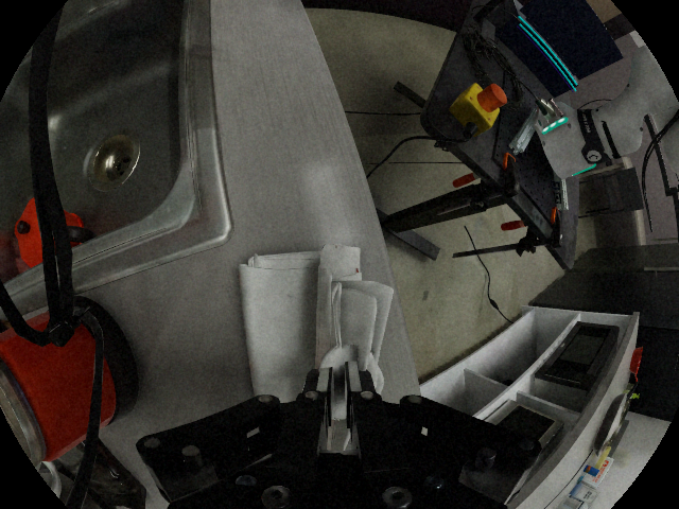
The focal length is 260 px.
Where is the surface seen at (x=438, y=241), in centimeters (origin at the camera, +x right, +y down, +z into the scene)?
(54.1, -7.2, 132.7)

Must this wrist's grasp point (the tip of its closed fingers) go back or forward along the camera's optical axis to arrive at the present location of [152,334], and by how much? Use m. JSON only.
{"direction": "forward", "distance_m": 0.020}

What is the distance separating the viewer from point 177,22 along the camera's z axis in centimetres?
22.8

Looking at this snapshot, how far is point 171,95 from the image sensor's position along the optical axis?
317 mm

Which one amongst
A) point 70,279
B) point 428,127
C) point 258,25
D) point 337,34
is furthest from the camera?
point 337,34

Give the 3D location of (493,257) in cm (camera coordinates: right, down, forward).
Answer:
(100.0, 1.7, 145.5)

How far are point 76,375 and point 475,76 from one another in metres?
0.77

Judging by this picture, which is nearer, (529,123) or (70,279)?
(70,279)

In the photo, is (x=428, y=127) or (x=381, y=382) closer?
(x=381, y=382)

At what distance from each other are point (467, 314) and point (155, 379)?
1539 millimetres

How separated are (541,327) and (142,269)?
6.744 ft

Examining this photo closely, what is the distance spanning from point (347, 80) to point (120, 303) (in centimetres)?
151.4

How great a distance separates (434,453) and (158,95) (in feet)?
1.82

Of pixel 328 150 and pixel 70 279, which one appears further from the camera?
pixel 328 150

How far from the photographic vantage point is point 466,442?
60mm

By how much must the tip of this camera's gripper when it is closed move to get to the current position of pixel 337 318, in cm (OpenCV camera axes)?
(0.0, -3.5, 0.2)

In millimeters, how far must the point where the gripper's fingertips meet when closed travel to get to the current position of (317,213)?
121

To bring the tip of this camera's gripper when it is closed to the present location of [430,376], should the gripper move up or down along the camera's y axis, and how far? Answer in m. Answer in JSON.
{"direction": "down", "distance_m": 0.625}

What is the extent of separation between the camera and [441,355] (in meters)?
1.30

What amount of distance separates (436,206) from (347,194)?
2.151 feet

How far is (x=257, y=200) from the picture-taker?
18.7 centimetres

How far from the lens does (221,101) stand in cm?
18.0

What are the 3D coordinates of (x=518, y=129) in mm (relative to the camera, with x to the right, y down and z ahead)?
(417, -291, 447)

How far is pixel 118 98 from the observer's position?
0.28 meters

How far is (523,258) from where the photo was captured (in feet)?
5.12

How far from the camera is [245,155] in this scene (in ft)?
0.61

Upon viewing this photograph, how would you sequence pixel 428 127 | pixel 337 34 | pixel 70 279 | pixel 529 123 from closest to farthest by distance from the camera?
pixel 70 279 → pixel 428 127 → pixel 529 123 → pixel 337 34
